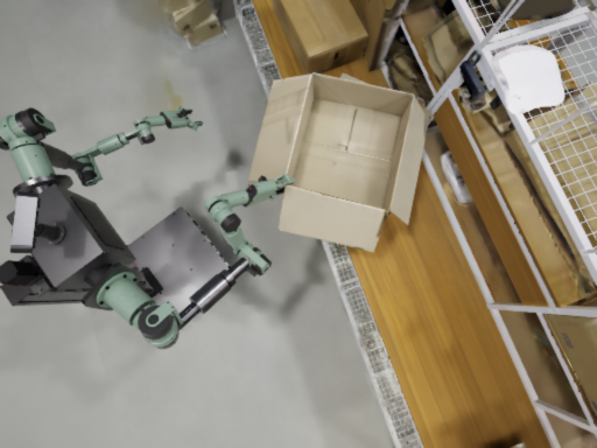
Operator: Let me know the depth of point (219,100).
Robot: about 2.66 m
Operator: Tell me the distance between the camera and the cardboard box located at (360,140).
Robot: about 1.41 m
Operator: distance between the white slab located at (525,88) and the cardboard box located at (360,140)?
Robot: about 0.57 m
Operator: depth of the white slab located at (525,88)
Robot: about 1.10 m
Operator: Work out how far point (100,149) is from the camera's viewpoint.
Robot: about 1.51 m
